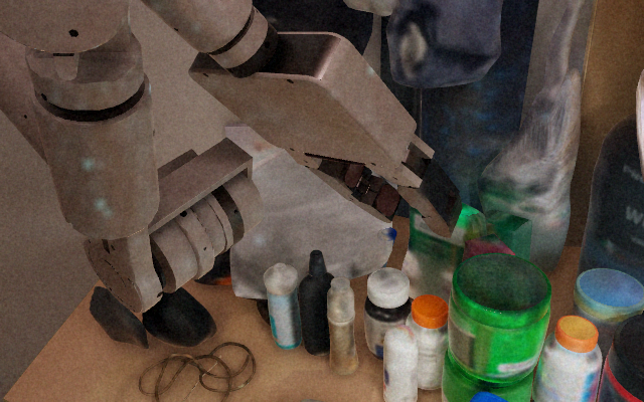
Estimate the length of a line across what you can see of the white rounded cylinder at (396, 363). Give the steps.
Actual size ≈ 3.6 cm
Endpoints: (383, 363), (417, 363)
Apparent size = 417 − 383 = 34 px
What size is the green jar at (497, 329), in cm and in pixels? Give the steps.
Actual size ≈ 12.7 cm
Endpoints: (495, 382), (502, 253)
Apparent size = √((502 − 495)² + (382 − 253)²) = 129 px
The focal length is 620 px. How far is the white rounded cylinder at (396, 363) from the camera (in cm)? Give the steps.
Depth = focal length × actual size / apparent size = 620 × 3.6 / 34 = 65.6 cm
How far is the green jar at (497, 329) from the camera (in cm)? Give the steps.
Depth = focal length × actual size / apparent size = 620 × 12.7 / 129 = 61.0 cm
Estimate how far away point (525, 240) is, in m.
0.76
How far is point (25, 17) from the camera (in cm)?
27.7
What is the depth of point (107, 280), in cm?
56.8
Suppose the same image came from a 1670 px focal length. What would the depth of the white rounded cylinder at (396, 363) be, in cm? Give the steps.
Depth = focal length × actual size / apparent size = 1670 × 3.6 / 34 = 176.8 cm
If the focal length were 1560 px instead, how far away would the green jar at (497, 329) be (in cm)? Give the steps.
Depth = focal length × actual size / apparent size = 1560 × 12.7 / 129 = 153.6 cm
